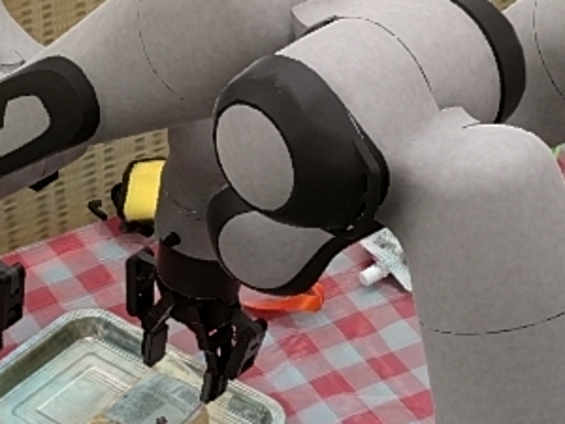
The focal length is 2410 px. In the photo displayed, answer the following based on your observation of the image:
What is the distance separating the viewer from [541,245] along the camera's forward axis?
4.634ft

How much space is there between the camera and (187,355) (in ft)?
7.179

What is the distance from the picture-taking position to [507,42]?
150.2 cm

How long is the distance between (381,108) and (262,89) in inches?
2.83

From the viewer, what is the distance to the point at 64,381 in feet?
7.156

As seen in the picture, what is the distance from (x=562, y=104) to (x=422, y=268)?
0.298 metres

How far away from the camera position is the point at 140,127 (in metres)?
1.602

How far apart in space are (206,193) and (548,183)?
52.6 cm

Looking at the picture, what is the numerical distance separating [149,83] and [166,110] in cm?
2.4

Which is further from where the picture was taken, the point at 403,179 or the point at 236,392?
the point at 236,392

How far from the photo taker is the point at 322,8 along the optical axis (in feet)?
4.916

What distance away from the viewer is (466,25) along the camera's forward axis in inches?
58.64

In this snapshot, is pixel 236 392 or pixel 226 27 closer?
pixel 226 27

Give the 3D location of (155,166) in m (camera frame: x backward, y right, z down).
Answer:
(-2.381, -0.126, -0.045)

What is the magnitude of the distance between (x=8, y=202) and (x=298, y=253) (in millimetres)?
923

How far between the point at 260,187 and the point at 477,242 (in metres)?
0.133

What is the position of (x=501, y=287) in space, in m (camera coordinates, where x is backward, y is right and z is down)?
(-1.411, 0.129, 0.044)

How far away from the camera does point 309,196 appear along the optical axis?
1419 mm

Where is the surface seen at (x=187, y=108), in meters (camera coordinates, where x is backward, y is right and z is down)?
(-1.576, -0.062, -0.068)

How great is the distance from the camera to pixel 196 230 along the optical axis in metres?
1.917
